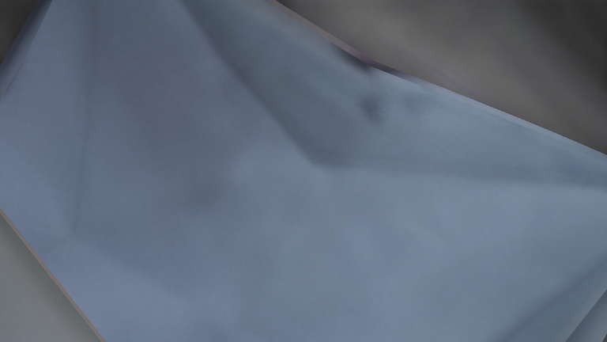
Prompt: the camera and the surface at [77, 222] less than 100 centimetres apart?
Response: yes

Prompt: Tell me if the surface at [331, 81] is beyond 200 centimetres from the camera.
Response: no

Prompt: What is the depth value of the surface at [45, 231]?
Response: 72.5 centimetres

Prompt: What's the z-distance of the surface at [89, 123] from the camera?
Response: 74.2 centimetres

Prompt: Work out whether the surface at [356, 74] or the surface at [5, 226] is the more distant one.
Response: the surface at [356, 74]

